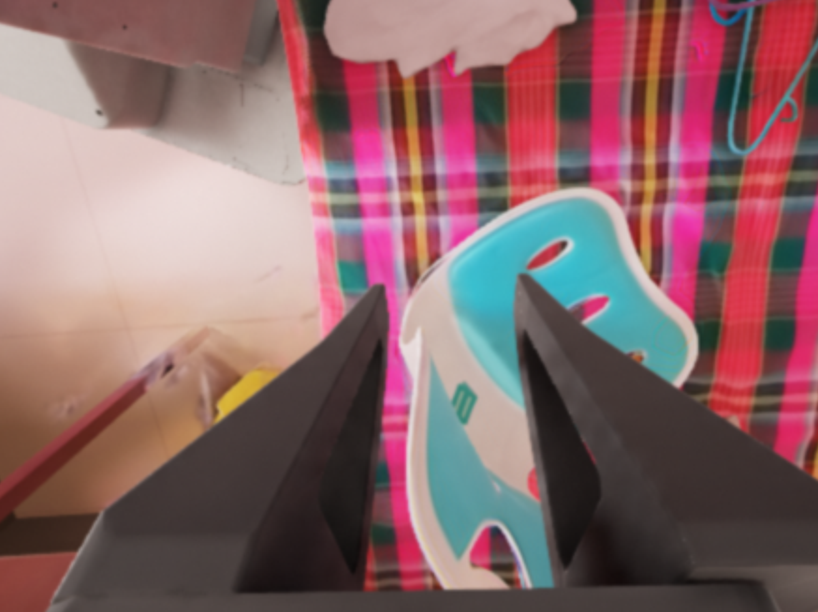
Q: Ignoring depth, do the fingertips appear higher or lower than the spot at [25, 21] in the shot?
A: lower
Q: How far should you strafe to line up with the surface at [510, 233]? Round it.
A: 3 in to the right
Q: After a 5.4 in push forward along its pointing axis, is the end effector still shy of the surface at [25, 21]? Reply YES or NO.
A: YES
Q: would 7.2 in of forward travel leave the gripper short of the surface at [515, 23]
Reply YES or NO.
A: YES
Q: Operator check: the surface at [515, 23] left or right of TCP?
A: right
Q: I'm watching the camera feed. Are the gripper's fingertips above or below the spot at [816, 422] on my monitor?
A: above
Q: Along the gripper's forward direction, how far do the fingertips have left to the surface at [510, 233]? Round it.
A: approximately 14 in
